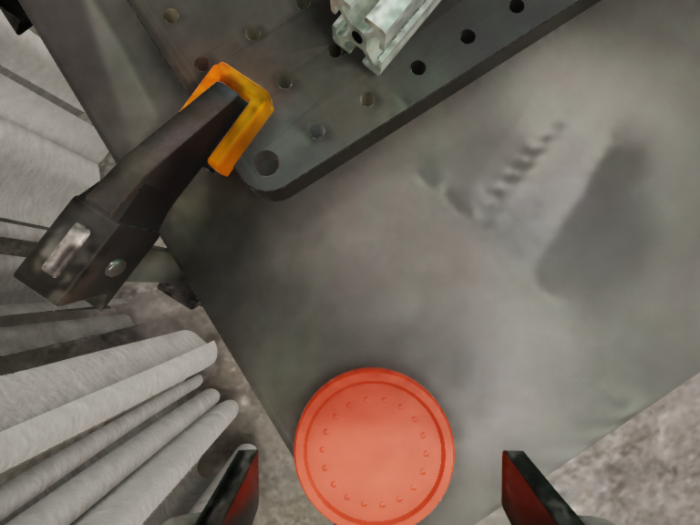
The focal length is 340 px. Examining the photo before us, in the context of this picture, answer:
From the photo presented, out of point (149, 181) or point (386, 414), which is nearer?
point (149, 181)

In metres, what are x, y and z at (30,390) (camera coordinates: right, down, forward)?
(-0.447, 0.179, 0.472)

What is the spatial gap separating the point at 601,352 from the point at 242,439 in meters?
1.020

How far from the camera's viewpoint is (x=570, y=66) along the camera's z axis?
15.9cm

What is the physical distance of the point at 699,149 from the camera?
0.157 m

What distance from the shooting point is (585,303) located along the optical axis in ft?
0.500

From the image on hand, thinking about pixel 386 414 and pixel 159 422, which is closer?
pixel 386 414

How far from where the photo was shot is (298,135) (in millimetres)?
141

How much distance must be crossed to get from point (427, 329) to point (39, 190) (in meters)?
1.057

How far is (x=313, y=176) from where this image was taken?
148mm

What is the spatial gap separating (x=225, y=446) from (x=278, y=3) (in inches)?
42.45

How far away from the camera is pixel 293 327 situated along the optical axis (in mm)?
152

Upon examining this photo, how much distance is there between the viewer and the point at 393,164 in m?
0.156

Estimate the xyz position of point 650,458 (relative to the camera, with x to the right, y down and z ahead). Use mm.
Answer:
(864, 562, 969)

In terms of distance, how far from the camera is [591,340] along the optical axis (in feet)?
0.497

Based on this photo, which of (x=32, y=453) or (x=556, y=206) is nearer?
(x=556, y=206)

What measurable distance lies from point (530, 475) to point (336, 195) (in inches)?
4.95
